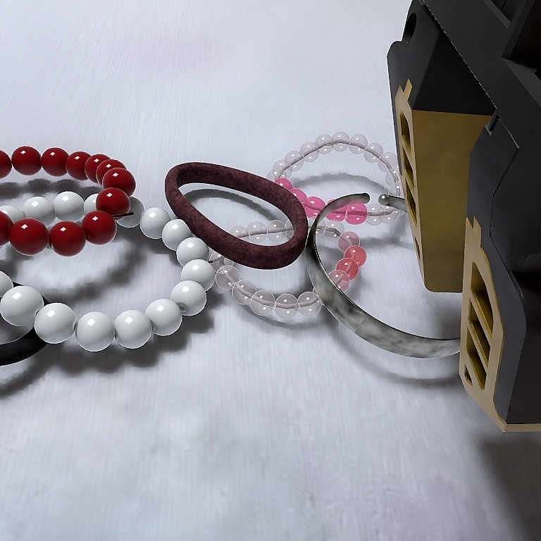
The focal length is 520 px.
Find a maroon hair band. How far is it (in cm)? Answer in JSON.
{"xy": [283, 258], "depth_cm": 15.7}
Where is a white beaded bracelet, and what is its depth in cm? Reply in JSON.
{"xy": [55, 317], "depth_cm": 12.8}
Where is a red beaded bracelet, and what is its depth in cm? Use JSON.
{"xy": [34, 237], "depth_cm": 13.7}
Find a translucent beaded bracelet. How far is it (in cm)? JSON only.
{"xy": [227, 282], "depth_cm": 15.5}
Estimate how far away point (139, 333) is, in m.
0.135
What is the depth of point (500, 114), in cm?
7.1
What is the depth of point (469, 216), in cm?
8.6
